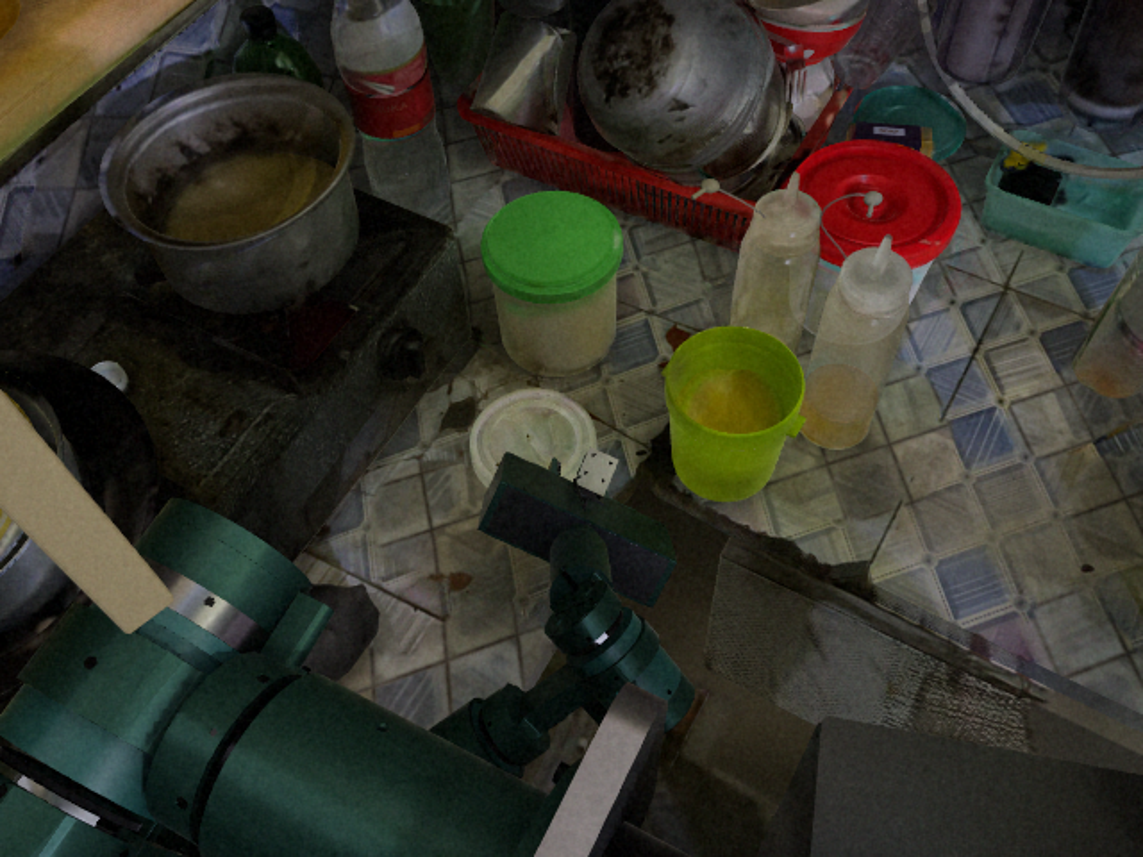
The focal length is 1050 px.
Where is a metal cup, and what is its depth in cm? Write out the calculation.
Position in the image: (515, 90)
Edges: (513, 126), (545, 23)
Span in pixels = sqrt((545 - 513)^2 + (126 - 23)^2) = 108 px
True span: about 11.2 cm
Depth = focal length * true span / span in pixels = 1050 * 11.2 / 108 = 108.9 cm
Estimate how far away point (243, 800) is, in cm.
37.9
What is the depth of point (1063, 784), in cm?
31.6
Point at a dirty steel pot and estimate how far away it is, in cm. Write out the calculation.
Position in the image: (700, 70)
Edges: (578, 87), (763, 87)
Span in pixels = 763 - 578 = 185 px
True span: about 18.6 cm
Depth = focal length * true span / span in pixels = 1050 * 18.6 / 185 = 105.6 cm
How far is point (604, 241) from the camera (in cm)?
100.9
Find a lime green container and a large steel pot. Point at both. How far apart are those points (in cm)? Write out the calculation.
Lime green container: at (734, 454), depth: about 92.6 cm
Large steel pot: at (243, 209), depth: about 95.3 cm
Difference in the image plane: about 49.4 cm
Depth difference = 95.3 - 92.6 = 2.7 cm
Straight-line distance = sqrt(difference in the image plane^2 + depth difference^2) = sqrt(49.4^2 + 2.7^2) = 49.5 cm
